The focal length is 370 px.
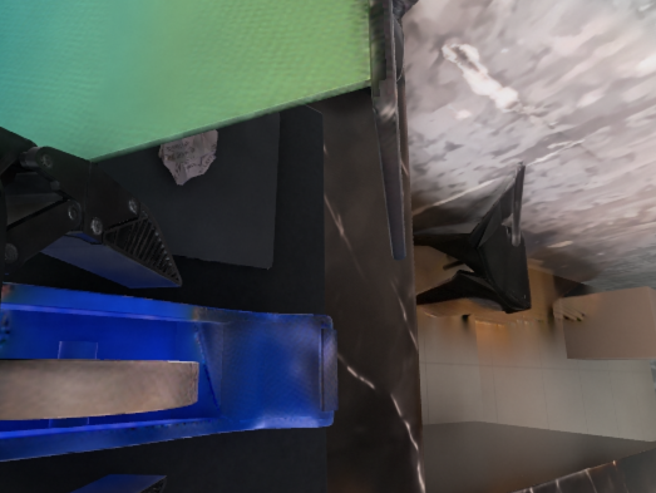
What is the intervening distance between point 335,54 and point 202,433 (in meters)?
0.156

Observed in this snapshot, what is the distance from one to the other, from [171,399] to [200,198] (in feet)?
0.502

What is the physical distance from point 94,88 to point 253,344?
5.05 inches

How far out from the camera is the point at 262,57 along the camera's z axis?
0.430 ft

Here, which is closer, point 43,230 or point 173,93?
point 43,230

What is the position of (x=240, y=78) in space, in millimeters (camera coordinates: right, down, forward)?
(-30, -55, 130)

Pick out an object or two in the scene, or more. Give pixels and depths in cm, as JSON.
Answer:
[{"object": "tape roll", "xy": [119, 390], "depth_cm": 9.7}]

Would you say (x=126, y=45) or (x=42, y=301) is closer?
(x=42, y=301)

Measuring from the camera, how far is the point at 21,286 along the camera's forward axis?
112mm

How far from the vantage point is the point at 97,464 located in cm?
16.6

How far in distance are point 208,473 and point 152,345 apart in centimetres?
8.2

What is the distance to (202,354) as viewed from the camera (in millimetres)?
182

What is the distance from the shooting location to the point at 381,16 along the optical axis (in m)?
0.121

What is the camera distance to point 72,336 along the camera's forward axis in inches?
6.57

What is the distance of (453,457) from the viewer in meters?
0.918

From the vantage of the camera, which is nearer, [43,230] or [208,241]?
[43,230]

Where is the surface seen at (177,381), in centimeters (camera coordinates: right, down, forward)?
(-5.0, 4.5, 11.5)

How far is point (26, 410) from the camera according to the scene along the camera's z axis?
0.277ft
